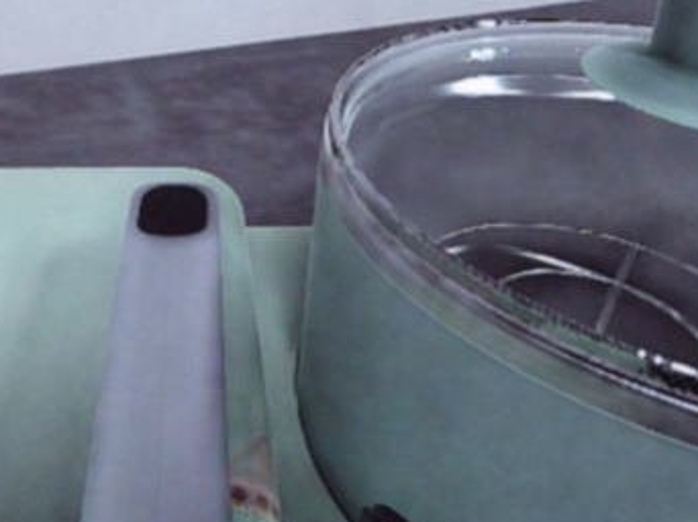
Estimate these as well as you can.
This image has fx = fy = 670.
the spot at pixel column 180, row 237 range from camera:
14.5 cm.
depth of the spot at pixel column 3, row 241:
19.0 cm.
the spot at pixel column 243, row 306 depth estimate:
18.8 cm.
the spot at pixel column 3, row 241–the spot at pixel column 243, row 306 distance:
7.9 cm.
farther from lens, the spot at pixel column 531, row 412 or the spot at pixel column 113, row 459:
The spot at pixel column 531, row 412.
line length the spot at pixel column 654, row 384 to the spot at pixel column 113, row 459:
8.1 cm.
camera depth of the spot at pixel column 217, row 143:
43.0 cm.
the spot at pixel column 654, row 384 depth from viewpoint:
11.1 cm.
